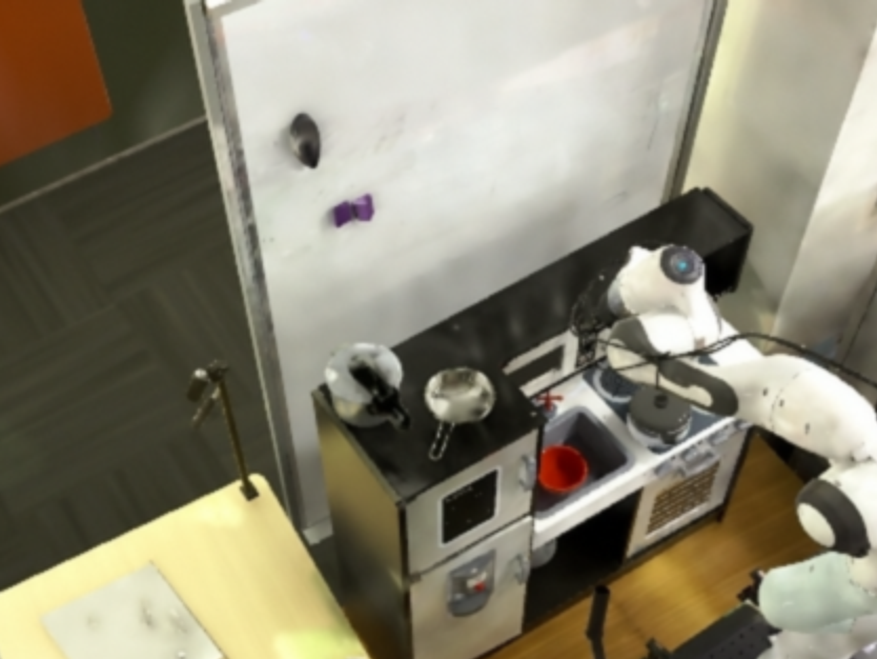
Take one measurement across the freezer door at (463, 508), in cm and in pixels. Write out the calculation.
True size: about 26.1 cm
Edges: (408, 540), (535, 468)
Size in pixels = sqrt((535 - 408)^2 + (540 - 468)^2) = 146 px
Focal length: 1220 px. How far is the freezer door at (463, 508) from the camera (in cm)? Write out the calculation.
Distance = focal length * true size / size in pixels = 1220 * 26.1 / 146 = 218.1 cm
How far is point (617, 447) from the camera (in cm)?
251.1
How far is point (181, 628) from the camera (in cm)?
254.3
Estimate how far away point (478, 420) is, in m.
2.127
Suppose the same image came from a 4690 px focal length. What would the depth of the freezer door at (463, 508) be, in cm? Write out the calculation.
Distance = focal length * true size / size in pixels = 4690 * 26.1 / 146 = 838.4 cm
